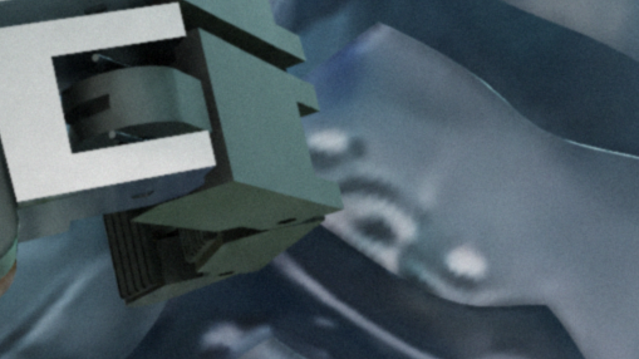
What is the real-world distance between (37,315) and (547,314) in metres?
0.132

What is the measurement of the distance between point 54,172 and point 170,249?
0.390 feet

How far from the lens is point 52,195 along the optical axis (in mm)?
187

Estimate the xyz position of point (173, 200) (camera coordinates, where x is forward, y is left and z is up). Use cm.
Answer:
(21.0, 2.2, -0.3)

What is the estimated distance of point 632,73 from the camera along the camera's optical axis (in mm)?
330

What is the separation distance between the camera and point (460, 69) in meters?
0.331

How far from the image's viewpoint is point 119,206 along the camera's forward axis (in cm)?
20.5

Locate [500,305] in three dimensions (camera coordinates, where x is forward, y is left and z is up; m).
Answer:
(0.303, -0.040, -0.028)

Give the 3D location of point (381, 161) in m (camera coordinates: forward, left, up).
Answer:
(0.326, -0.015, 0.004)

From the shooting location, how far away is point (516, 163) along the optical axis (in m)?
0.318

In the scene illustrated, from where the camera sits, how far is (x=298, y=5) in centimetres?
38.1

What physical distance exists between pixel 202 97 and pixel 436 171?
122 millimetres

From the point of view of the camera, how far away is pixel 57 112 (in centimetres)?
19.0

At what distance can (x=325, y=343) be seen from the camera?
33.9 cm

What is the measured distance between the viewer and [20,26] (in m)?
0.191

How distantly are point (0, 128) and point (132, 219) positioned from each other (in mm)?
35
